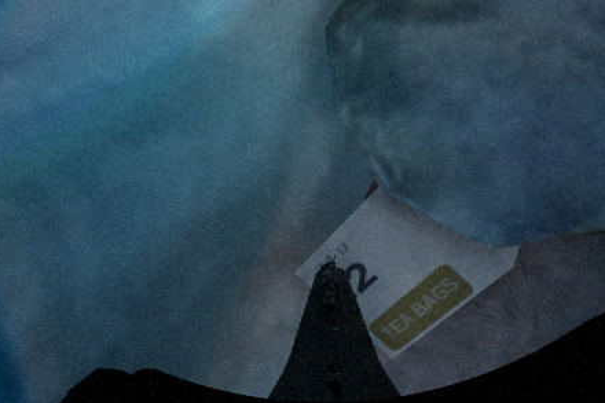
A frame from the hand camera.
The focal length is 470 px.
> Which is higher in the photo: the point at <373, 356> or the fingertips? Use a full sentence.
In the photo, the fingertips appear higher than the point at <373, 356>.
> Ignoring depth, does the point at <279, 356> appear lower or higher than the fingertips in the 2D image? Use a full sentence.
The point at <279, 356> is lower in the 2D image.
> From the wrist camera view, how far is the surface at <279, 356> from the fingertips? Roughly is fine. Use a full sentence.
From the fingertips, the distance to the surface at <279, 356> comes to 10 centimetres.
